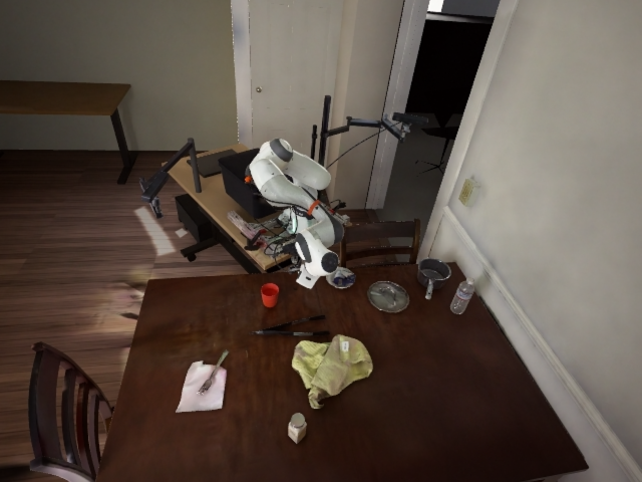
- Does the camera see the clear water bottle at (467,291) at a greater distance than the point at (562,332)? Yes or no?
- Yes.
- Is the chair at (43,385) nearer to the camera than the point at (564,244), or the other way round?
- The chair at (43,385).
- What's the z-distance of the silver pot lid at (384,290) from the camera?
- 1.75 m.
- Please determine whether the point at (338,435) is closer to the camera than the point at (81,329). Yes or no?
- Yes.
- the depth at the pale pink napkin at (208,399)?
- 1.29 m.
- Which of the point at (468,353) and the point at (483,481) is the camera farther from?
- The point at (468,353).
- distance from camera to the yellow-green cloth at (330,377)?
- 1.34 m.
